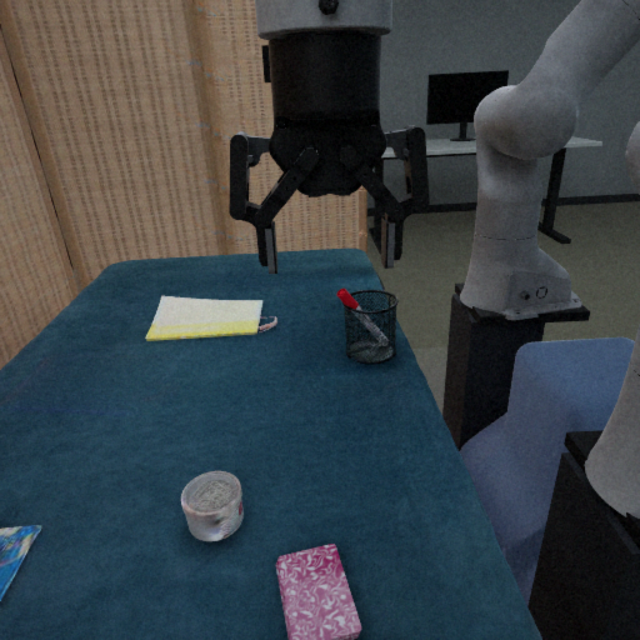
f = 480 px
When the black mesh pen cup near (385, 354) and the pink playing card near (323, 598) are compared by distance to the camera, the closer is the pink playing card.
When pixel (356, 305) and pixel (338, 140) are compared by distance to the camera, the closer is pixel (338, 140).
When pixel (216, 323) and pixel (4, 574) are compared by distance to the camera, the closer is pixel (4, 574).
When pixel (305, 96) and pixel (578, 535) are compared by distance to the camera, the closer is pixel (305, 96).
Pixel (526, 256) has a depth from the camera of eighty-seven centimetres.
